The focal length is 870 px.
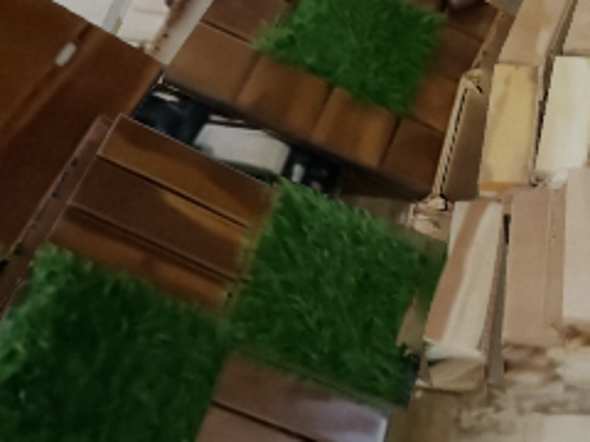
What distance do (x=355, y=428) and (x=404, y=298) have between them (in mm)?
118

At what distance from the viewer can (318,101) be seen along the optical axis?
825 millimetres

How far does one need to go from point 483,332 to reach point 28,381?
32.1cm

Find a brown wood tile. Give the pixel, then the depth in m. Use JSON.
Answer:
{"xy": [372, 50], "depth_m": 0.867}

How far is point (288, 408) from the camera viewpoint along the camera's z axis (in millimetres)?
671

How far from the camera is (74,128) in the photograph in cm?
75.4

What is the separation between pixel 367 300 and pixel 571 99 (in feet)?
0.873

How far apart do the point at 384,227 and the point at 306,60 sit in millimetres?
186

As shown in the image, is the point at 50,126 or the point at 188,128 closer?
the point at 50,126

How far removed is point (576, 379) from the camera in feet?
2.261

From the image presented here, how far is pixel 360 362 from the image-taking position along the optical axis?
692 millimetres

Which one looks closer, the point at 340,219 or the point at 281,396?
the point at 281,396

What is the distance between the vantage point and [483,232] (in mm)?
725

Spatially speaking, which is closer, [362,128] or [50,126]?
[50,126]

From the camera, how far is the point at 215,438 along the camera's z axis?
0.642m

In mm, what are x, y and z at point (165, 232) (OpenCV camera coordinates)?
(-96, 9, 705)

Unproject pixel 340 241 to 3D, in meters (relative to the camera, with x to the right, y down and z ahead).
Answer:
(0.040, 0.018, 0.742)

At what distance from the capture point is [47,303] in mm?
635
